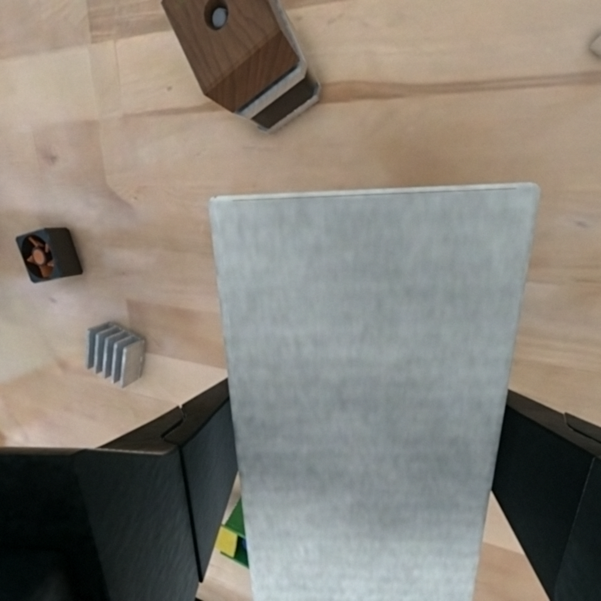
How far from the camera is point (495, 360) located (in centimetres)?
6.2

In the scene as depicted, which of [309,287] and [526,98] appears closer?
[309,287]

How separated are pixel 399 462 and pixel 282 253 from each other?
2.21 inches

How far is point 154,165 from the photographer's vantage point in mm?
218

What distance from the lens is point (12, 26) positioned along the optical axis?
22.6 centimetres

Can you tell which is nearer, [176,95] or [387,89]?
[387,89]

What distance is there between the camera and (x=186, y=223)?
222mm

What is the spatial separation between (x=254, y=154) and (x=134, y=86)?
0.338 ft

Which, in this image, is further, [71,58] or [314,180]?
[71,58]

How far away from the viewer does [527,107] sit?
145mm

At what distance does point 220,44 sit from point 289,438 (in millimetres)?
146

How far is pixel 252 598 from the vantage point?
30.8cm

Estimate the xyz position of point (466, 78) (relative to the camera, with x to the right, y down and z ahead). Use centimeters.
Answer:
(8.4, -11.2, 15.0)

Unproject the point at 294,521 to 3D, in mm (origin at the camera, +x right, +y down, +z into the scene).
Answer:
(-2, 58, 77)

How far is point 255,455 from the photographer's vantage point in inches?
2.86

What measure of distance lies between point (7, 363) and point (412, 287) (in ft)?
1.521

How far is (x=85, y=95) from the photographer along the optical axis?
0.726ft
